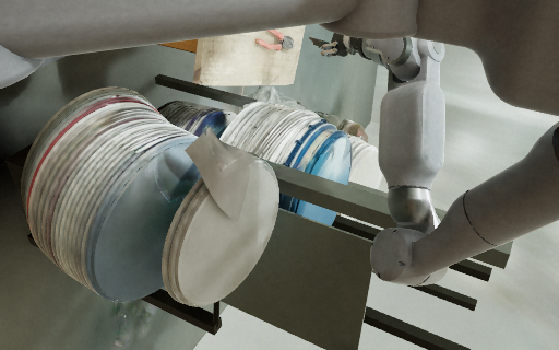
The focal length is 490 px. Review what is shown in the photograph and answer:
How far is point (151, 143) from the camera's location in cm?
88.8

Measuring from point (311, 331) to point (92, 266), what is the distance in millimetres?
619

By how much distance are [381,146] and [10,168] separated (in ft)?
2.90

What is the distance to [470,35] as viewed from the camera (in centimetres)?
50.4

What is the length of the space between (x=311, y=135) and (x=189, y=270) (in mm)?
502

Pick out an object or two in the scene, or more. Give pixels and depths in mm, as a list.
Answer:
- drum heads (166,259): 828 mm

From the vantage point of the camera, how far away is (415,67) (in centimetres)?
85.5

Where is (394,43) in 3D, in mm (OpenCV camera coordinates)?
(198, -227, 850)

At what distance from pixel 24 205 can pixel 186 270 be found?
0.35 metres

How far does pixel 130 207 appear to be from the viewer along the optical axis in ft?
2.87

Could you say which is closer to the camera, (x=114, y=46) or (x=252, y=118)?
(x=114, y=46)

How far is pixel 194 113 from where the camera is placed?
1343 mm

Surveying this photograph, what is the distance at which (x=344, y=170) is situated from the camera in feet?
4.57

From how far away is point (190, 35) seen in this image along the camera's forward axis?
483 millimetres

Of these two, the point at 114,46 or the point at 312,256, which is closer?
the point at 114,46

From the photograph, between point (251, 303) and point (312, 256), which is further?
point (251, 303)

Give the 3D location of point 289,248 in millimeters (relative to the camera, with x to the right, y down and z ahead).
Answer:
(24, 173, 1155)

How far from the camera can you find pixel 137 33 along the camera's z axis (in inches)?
18.02
